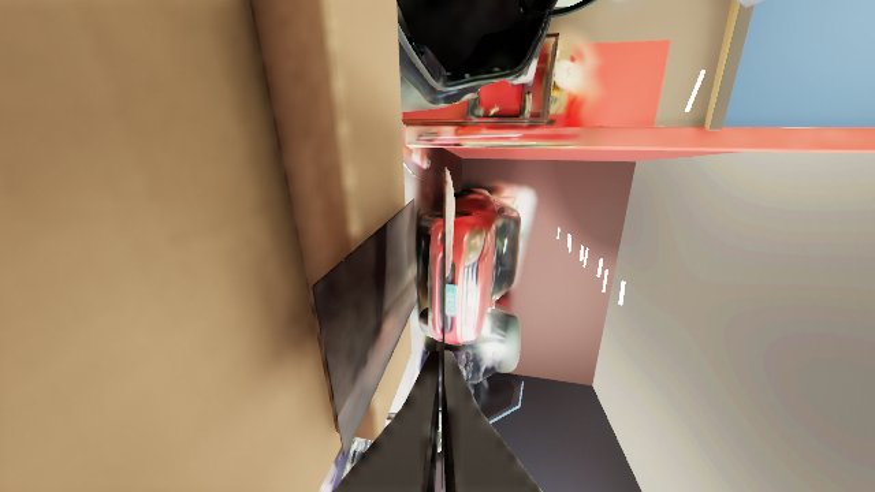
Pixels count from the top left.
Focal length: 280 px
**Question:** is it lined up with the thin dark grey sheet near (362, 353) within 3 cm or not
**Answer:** no

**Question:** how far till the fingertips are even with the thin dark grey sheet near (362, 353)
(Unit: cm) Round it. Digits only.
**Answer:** 3

